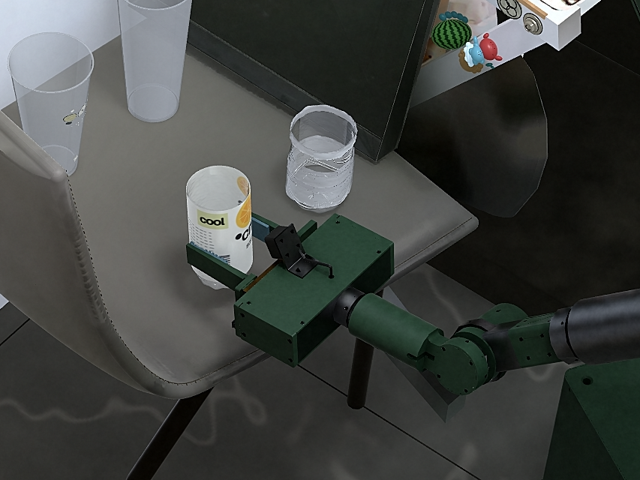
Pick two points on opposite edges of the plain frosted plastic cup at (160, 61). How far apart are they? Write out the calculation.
Real span ≈ 6.2 cm
Endpoints: (123, 61), (184, 61)
Apparent span = 184 − 123 = 61 px
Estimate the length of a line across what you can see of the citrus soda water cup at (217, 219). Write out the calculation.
Real span ≈ 6.0 cm
Endpoints: (188, 221), (251, 218)
Apparent span = √((251 − 188)² + (221 − 218)²) = 63 px
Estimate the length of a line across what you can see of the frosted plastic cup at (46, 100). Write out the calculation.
Real span ≈ 7.1 cm
Endpoints: (15, 96), (86, 107)
Apparent span = √((86 − 15)² + (107 − 96)²) = 72 px
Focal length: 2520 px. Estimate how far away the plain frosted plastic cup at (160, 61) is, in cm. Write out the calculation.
Depth = focal length × real span / apparent span = 2520 × 6.2 / 61 = 256.1 cm
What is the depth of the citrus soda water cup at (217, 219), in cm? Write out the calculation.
Depth = focal length × real span / apparent span = 2520 × 6.0 / 63 = 240.0 cm
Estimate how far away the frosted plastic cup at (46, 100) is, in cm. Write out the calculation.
Depth = focal length × real span / apparent span = 2520 × 7.1 / 72 = 248.5 cm
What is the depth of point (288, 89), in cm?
265.0
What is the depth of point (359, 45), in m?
2.573
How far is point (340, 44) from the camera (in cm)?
258.7
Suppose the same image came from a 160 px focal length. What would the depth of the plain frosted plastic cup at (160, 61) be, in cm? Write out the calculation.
Depth = focal length × real span / apparent span = 160 × 6.2 / 61 = 16.3 cm
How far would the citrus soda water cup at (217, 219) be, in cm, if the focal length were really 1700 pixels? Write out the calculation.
Depth = focal length × real span / apparent span = 1700 × 6.0 / 63 = 161.9 cm
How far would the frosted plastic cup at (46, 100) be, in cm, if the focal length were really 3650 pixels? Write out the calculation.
Depth = focal length × real span / apparent span = 3650 × 7.1 / 72 = 359.9 cm
